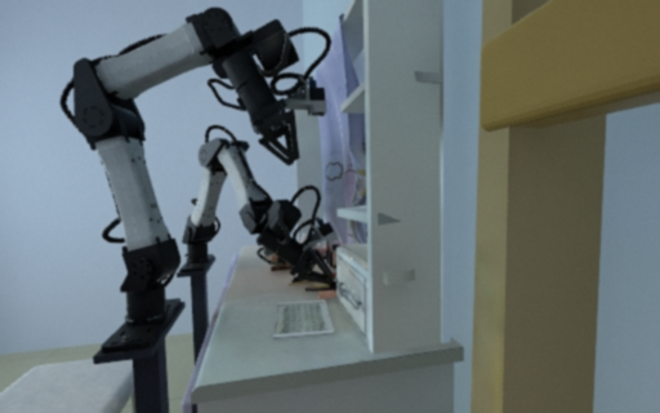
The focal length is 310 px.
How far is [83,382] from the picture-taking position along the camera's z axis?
85.7 cm

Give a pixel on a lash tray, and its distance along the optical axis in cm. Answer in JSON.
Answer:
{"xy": [302, 322], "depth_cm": 56.4}

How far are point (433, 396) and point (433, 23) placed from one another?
0.582 metres

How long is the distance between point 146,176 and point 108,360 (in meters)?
0.305

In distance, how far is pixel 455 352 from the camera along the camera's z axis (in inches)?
18.83

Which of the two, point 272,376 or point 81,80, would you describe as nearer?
point 272,376

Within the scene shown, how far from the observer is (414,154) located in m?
0.466

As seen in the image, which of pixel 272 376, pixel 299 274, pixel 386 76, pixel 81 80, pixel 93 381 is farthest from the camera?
pixel 93 381

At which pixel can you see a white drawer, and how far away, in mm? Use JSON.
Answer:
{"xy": [353, 278], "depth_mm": 561}

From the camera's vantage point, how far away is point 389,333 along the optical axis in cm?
46.9

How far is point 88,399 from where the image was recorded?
2.583ft

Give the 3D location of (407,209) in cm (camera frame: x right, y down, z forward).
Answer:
(11.9, 0.5, 46.7)

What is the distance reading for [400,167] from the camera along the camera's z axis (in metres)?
0.461

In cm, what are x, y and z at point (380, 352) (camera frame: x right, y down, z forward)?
(7.8, 22.4, 46.7)

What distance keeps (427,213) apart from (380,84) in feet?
0.678

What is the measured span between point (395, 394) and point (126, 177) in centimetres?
57.0

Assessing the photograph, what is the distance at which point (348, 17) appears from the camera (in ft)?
2.176

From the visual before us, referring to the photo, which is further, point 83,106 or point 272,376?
point 83,106

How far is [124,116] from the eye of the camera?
53.4 cm
